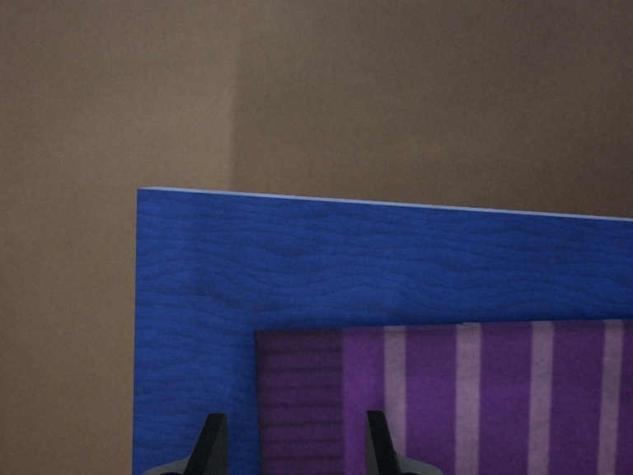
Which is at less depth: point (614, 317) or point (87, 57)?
Point (614, 317) is in front.
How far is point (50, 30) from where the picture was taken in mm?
I'd say 267 mm.
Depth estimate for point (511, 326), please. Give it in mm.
183 mm from the camera.
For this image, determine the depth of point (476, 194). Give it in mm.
It's 279 mm away.
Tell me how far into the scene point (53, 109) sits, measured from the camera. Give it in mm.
Close to 273 mm.
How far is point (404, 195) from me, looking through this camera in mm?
The depth is 279 mm.
